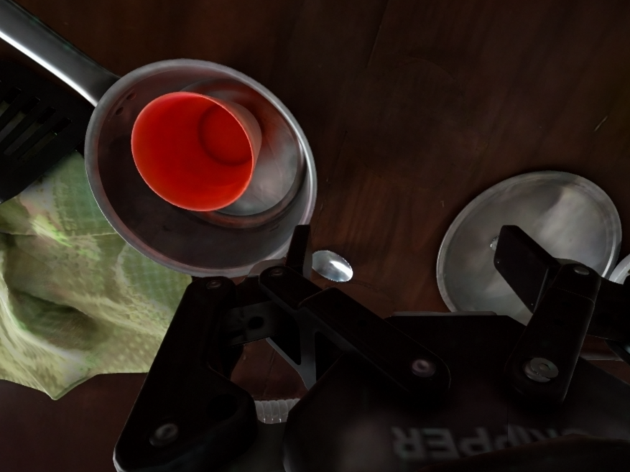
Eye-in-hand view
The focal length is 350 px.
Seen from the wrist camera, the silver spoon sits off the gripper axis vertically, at 10.9cm down.
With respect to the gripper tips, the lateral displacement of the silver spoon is 4.6cm to the left.
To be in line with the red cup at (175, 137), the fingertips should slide 15.4cm to the left.
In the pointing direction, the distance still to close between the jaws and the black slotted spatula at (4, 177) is 11.0cm.
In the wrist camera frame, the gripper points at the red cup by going up.
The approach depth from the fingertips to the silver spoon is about 15.7cm.
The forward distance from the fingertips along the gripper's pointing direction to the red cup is 11.9cm.
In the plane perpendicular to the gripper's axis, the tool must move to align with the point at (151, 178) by 15.5cm to the left and 0.4cm up.
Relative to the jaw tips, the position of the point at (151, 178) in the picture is higher.
